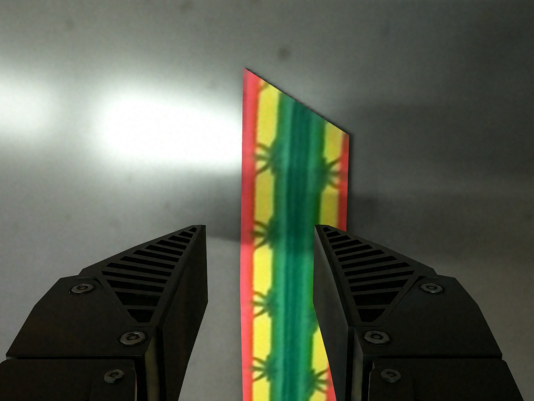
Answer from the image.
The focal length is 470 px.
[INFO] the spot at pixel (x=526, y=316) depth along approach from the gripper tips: 2.1 in
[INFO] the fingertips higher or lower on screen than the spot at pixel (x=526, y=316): higher
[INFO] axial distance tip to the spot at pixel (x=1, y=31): 2.1 in
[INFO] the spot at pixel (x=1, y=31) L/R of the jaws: left
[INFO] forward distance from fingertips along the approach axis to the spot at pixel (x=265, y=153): 2.0 in
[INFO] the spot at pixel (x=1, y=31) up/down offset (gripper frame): up 3.1 in
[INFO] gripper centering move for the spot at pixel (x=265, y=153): right 0.1 in; up 1.2 in
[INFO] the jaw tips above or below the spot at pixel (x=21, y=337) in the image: above
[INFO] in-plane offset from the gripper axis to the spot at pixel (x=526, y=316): right 4.8 in; down 1.8 in
